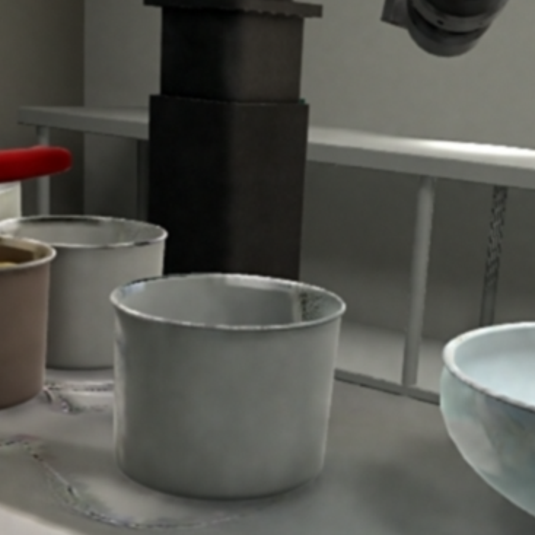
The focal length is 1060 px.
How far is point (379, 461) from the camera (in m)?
0.601
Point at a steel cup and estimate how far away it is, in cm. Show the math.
Location: (209, 414)
Endpoints: (114, 387), (332, 387)
Size in the image = 332 - 114 = 218 px
Real size ≈ 11.1 cm
Depth = focal length * real size / size in the image = 1060 * 11.1 / 218 = 54.0 cm
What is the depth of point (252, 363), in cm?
51.0
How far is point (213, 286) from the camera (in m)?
0.614
